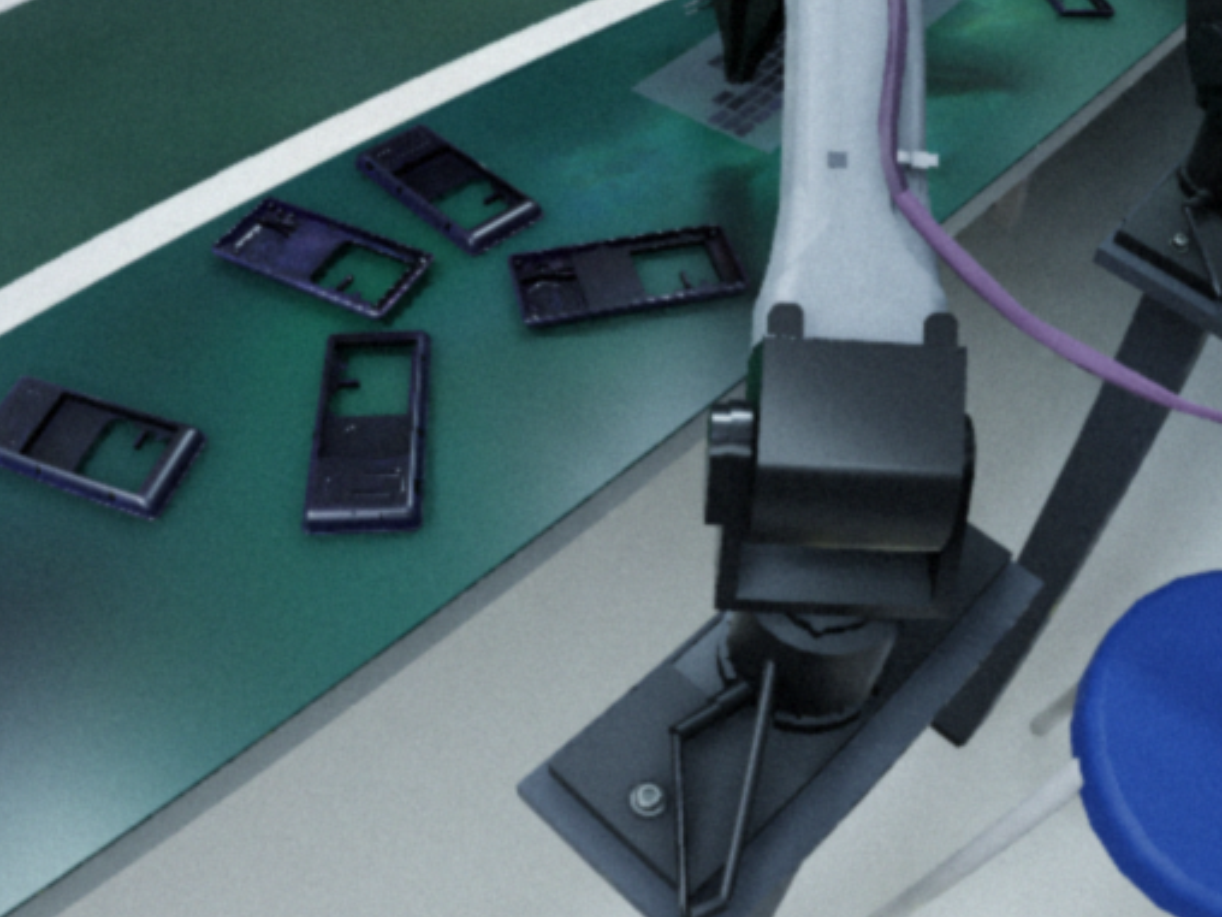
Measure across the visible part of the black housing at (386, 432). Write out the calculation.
Real size ≈ 5.5 cm
Edge pixels: (315, 429), (427, 435)
Size in the image = √((427 − 315)² + (435 − 429)²) = 112 px
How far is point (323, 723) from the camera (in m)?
0.449
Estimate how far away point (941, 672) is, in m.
0.427
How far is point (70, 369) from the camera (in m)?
0.549
